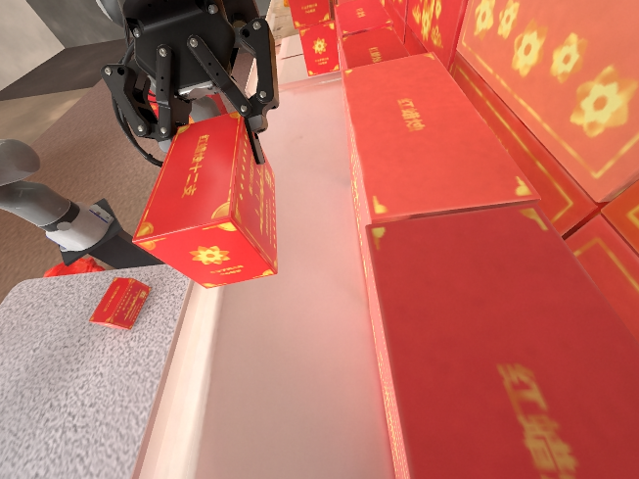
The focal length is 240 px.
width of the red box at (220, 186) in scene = 4 inches
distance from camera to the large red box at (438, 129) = 5 inches
